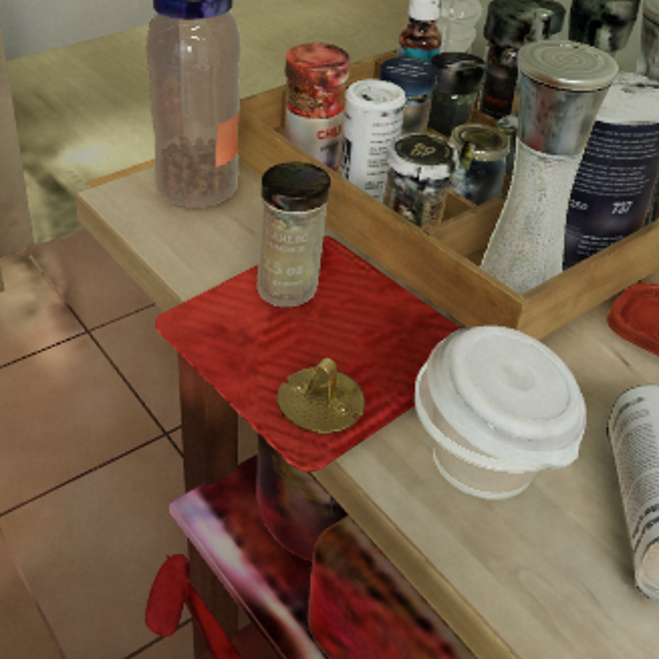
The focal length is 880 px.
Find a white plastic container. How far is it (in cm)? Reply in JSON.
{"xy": [494, 478], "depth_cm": 51.0}
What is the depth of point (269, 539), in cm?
96.4
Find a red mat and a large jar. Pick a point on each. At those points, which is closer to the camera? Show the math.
Red mat: at (256, 335), depth ≈ 64.7 cm
Large jar: at (198, 95), depth ≈ 72.3 cm
Compare the depths: 64.7 < 72.3
Answer: red mat
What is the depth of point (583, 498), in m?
0.530
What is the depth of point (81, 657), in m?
1.362
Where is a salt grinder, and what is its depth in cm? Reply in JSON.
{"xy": [537, 240], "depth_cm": 63.5}
